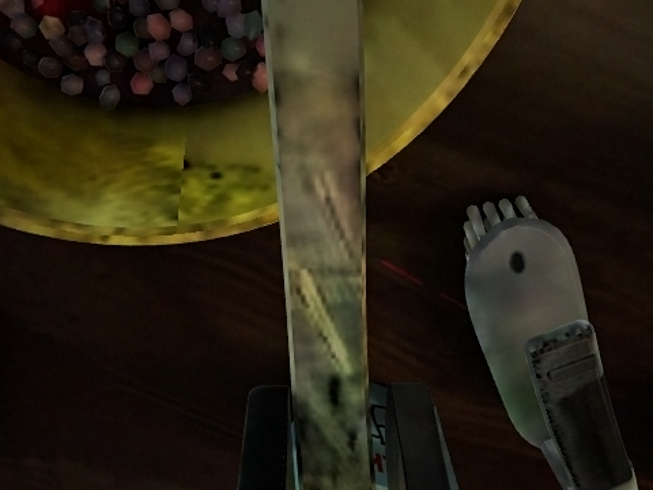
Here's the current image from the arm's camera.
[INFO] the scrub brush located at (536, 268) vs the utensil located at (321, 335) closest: the utensil
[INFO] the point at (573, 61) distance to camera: 191 millimeters
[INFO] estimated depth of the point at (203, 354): 240 millimeters
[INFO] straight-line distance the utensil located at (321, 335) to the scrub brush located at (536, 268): 122 millimeters
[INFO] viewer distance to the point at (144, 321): 232 millimeters
